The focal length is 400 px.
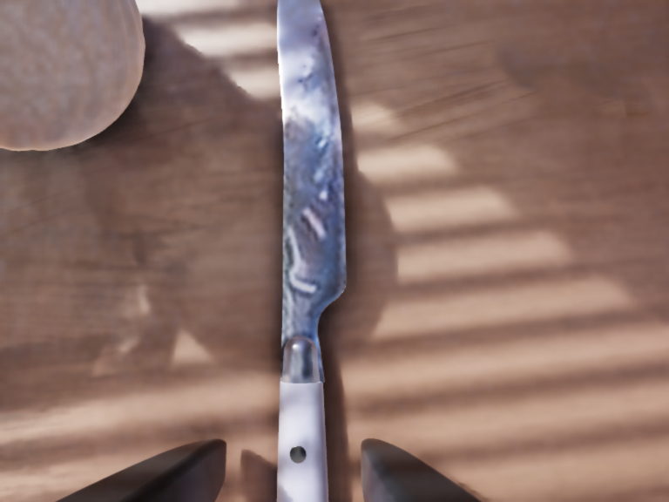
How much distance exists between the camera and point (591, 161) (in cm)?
14.0

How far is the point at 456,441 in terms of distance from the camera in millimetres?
130

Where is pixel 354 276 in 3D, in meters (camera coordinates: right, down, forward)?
(0.007, 0.009, 0.136)

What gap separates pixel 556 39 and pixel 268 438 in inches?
6.75

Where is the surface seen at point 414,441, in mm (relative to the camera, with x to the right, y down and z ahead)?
(26, 61, 130)

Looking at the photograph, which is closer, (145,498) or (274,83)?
(145,498)

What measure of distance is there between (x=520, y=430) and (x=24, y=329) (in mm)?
167

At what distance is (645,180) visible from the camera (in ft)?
0.458

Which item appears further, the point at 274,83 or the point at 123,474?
the point at 274,83

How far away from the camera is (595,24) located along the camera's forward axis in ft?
0.480

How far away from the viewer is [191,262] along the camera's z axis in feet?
0.449

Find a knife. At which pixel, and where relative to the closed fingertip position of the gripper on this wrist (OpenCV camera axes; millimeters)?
(300, 449), offset (2, -5, -5)

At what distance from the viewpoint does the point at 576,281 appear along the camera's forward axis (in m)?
0.136

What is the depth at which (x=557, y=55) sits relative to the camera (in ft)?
0.476

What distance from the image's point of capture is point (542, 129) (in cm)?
14.2

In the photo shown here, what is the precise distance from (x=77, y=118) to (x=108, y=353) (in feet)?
0.244
